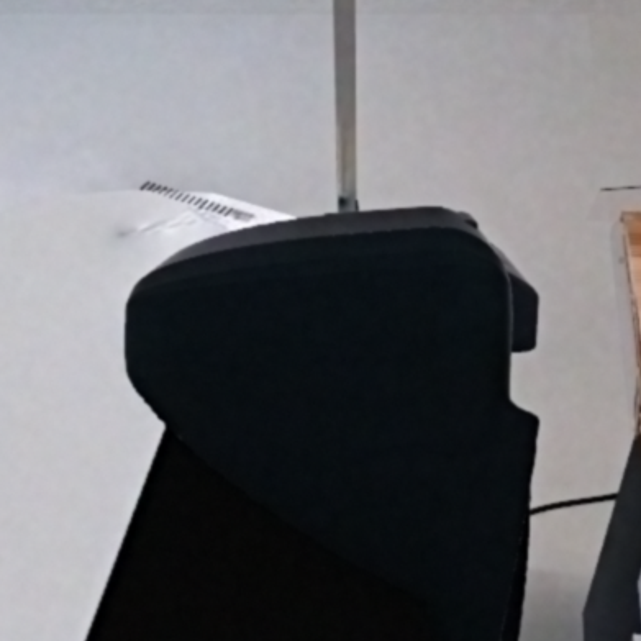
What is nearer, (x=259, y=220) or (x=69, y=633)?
(x=69, y=633)

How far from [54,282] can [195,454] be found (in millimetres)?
234

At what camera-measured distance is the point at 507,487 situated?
1.684 feet

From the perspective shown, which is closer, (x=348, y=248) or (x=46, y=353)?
(x=348, y=248)

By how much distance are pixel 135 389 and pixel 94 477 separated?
0.274 ft

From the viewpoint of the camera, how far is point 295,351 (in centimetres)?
56.3

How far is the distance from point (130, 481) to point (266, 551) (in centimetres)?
10.6

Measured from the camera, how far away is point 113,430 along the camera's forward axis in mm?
653

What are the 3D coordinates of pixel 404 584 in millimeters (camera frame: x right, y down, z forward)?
(48, 154, 557)

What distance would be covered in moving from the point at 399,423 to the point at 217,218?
0.374m

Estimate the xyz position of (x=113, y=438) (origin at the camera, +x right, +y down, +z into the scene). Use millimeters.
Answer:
(-144, 83, 647)

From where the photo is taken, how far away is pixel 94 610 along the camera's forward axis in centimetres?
54.6

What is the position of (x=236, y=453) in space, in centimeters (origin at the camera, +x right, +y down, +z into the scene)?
(-5.4, 8.6, 60.7)

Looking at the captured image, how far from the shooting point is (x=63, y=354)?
2.339 feet

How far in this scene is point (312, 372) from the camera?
1.828 feet

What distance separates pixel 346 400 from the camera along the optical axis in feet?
1.789

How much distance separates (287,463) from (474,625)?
0.141 m

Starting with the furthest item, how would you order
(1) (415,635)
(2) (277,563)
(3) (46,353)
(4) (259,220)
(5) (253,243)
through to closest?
(4) (259,220), (3) (46,353), (5) (253,243), (2) (277,563), (1) (415,635)

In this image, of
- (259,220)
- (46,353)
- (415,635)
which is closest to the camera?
(415,635)

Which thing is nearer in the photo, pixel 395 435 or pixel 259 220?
pixel 395 435

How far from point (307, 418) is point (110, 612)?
164mm

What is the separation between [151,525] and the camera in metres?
0.596

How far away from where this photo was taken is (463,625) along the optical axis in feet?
1.795
